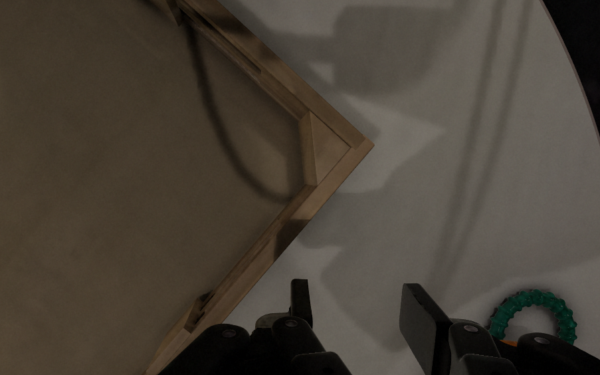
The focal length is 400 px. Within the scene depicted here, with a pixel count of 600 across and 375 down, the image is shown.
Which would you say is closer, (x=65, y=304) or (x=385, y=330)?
(x=65, y=304)

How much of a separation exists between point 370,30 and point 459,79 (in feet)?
0.22

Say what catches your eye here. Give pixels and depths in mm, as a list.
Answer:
- teal green ring (565,332): 276 mm

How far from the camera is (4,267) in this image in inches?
9.27

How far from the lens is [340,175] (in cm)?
20.6

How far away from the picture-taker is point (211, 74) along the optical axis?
0.25 meters

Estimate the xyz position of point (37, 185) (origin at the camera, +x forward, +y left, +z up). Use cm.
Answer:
(23.7, 15.9, 0.1)

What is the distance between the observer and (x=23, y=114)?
0.23 metres

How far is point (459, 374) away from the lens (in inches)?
3.99

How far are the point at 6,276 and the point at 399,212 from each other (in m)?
0.25

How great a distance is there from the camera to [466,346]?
0.362 feet

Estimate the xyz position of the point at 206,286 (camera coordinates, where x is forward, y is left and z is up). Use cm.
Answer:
(25.1, 6.1, -6.4)

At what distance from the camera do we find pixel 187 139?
0.25m

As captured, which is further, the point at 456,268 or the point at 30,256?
the point at 456,268

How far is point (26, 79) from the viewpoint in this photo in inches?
9.22

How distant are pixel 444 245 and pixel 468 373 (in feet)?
0.62

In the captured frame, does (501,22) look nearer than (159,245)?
No
